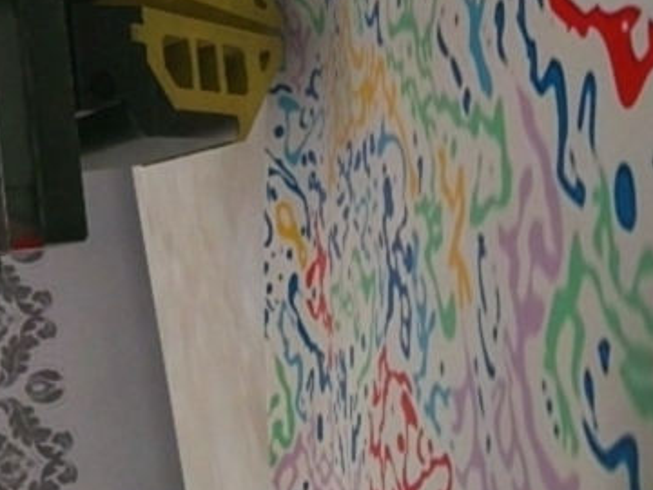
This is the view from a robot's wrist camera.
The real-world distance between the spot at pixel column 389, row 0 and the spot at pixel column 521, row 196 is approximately 76mm.
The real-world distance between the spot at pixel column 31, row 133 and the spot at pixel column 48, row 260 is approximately 306mm.
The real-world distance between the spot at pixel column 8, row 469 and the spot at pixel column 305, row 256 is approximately 239mm.
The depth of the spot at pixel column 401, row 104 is 194mm.
